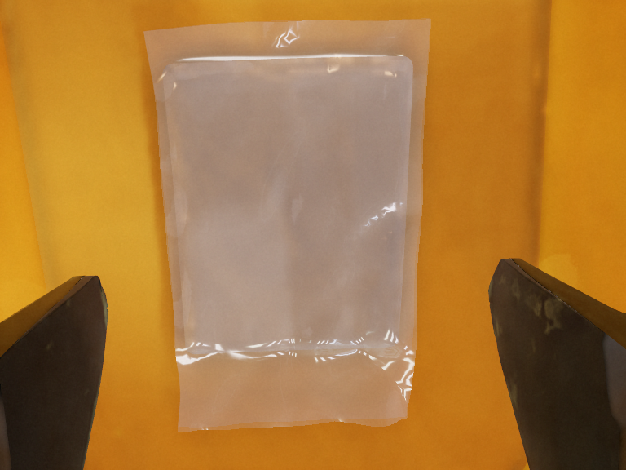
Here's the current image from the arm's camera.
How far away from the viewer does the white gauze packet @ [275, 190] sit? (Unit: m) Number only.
0.199

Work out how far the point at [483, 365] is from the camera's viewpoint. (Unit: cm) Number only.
22.7

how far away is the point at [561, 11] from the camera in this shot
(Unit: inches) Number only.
7.3

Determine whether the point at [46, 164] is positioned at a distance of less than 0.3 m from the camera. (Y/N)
Y

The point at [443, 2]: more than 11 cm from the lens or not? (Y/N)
Y

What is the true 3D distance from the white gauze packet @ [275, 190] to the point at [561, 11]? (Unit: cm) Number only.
8.8

